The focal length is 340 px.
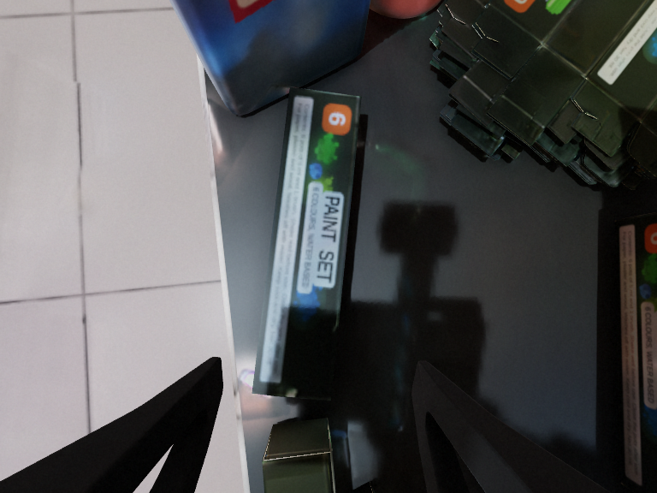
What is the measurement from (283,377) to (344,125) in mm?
145

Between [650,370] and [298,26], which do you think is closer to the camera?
[298,26]

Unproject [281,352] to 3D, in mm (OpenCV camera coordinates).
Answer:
(-26, 57, 181)

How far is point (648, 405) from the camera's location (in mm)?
203

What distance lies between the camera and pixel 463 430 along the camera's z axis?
0.07 m

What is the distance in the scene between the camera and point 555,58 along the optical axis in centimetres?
20.4

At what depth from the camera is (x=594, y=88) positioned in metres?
0.20

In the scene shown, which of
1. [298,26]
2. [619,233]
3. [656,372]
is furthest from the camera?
[619,233]

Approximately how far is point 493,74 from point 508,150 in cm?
4.7

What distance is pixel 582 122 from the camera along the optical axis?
20.1 centimetres

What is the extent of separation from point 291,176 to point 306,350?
96mm

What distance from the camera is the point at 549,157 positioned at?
0.723 ft

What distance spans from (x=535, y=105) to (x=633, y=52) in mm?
72

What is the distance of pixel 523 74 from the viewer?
0.20 metres

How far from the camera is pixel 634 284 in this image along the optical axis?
8.53 inches

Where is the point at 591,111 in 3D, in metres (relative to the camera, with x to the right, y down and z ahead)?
(0.158, -0.081, 0.202)

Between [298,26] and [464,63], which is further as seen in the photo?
[464,63]
